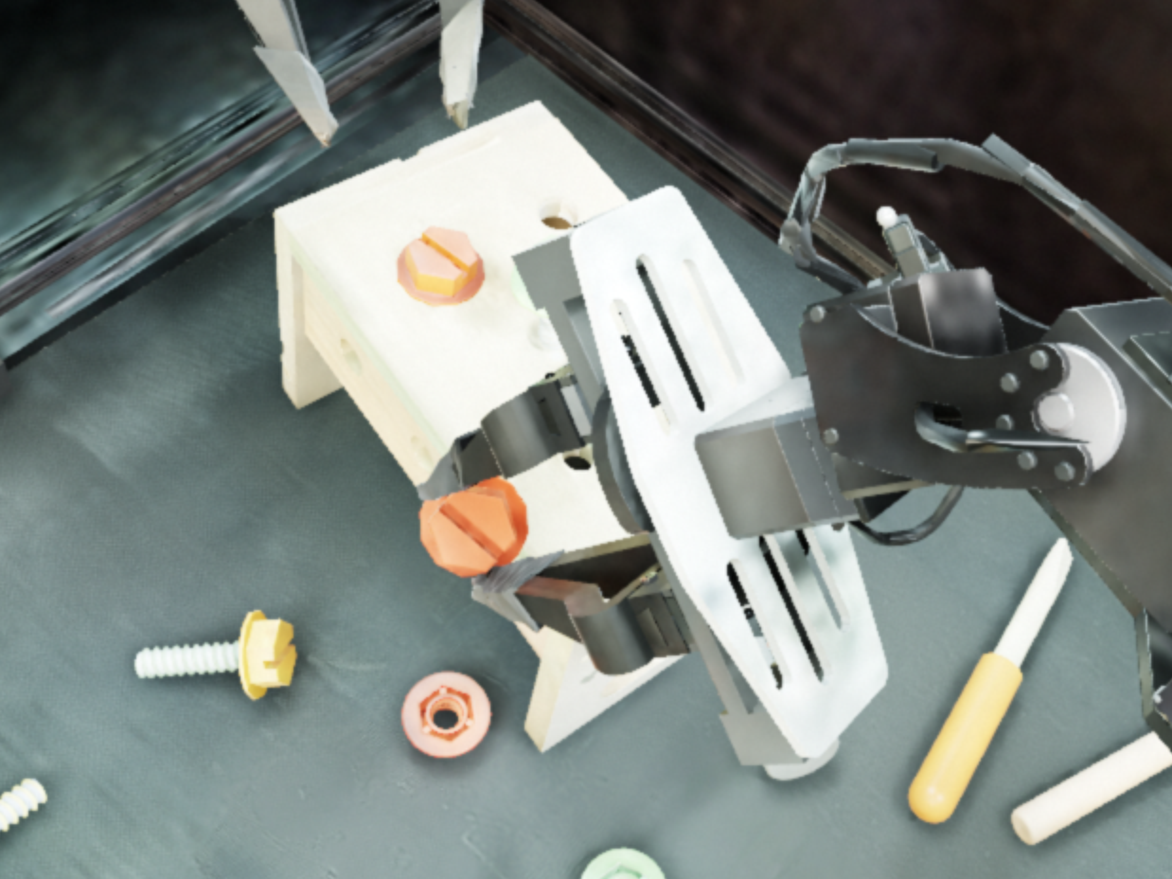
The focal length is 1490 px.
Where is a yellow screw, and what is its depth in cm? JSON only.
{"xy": [273, 660], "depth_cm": 58.3}
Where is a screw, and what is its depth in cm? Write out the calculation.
Position in the image: (421, 273)
Opposite edges: (416, 238), (466, 300)
Span in the image = √((466 - 416)² + (300 - 238)²) = 80 px
Actual span ≈ 3.0 cm
Depth = focal length · actual span / span in the image = 1490 · 3.0 / 80 = 55.9 cm
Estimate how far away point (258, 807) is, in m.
0.57
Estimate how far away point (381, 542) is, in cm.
64.3
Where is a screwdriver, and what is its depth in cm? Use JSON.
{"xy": [996, 679], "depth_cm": 64.2}
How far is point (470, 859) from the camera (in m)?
0.57
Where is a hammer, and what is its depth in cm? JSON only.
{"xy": [1042, 811], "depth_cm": 61.5}
